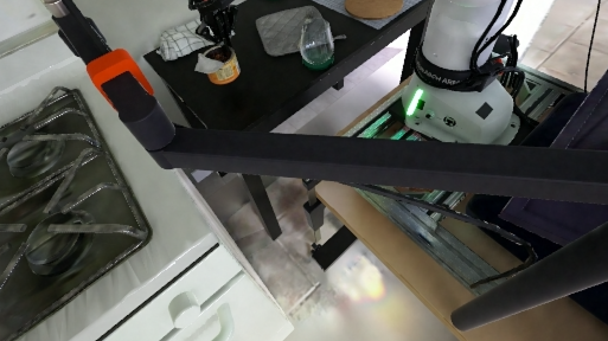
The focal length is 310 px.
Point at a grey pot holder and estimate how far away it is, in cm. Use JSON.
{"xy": [276, 38], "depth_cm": 94.8}
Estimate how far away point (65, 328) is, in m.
0.367
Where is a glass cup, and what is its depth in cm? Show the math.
Pixel: (320, 49)
Edges: (317, 18), (317, 63)
Size in pixels = 63 - 18 = 45 px
Real size ~ 11.9 cm
Distance from the camera = focal length * real size / size in pixels = 310 * 11.9 / 45 = 82.0 cm
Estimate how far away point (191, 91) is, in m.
0.865
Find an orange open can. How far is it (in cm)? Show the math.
Pixel: (215, 72)
Edges: (199, 72), (237, 59)
Size in pixels = sqrt((237 - 199)**2 + (72 - 59)**2) = 40 px
Real size ~ 9.8 cm
Distance from the camera = focal length * real size / size in pixels = 310 * 9.8 / 40 = 76.0 cm
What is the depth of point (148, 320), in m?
0.413
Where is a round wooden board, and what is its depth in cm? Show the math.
Pixel: (366, 0)
Edges: (345, 3), (402, 3)
Size in pixels = 402 - 345 = 57 px
Real size ~ 17.8 cm
Distance from the camera = focal length * real size / size in pixels = 310 * 17.8 / 57 = 96.8 cm
